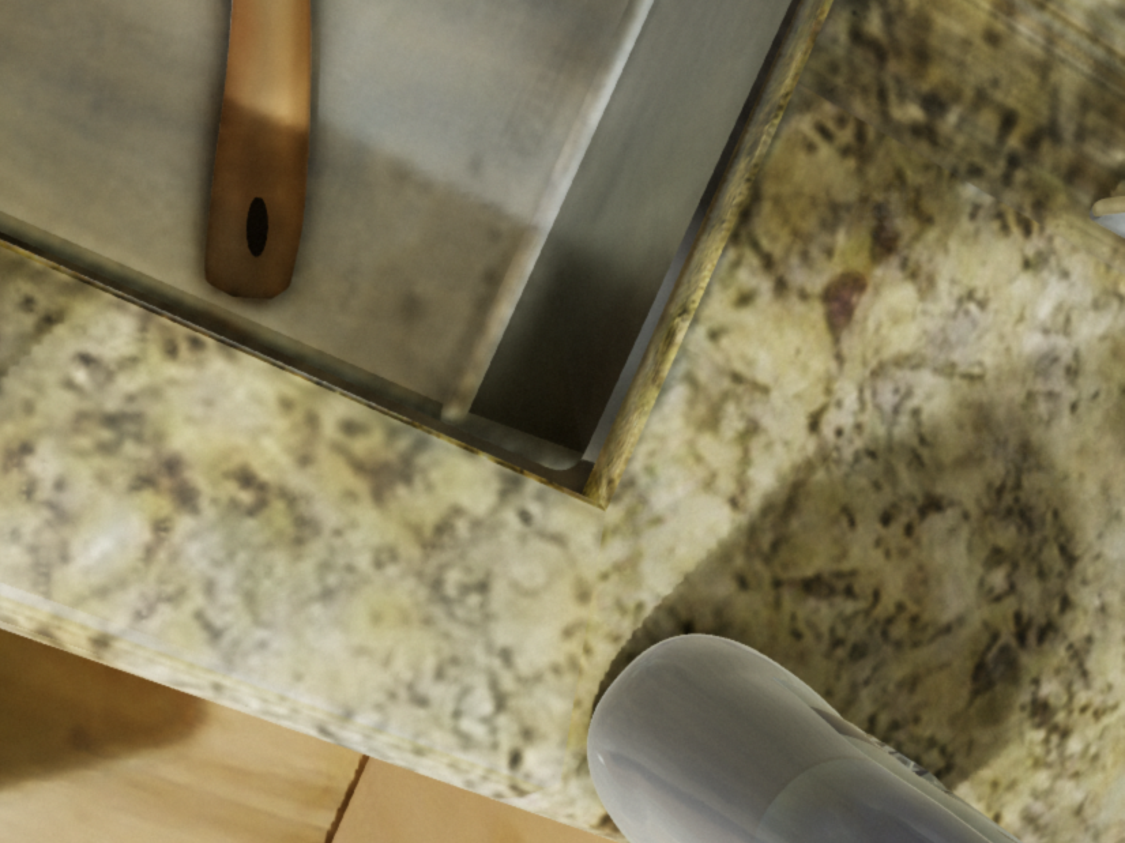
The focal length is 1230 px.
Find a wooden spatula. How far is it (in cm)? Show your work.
Location: (266, 105)
Edge pixels: (229, 42), (311, 49)
Size in the image = sqrt((311 - 229)^2 + (49 - 42)^2) = 82 px
Real size: about 3.0 cm
Distance from the camera = focal length * real size / size in the image = 1230 * 3.0 / 82 = 45.0 cm
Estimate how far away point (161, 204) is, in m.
0.455
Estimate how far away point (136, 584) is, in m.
0.321
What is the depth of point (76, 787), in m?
1.189
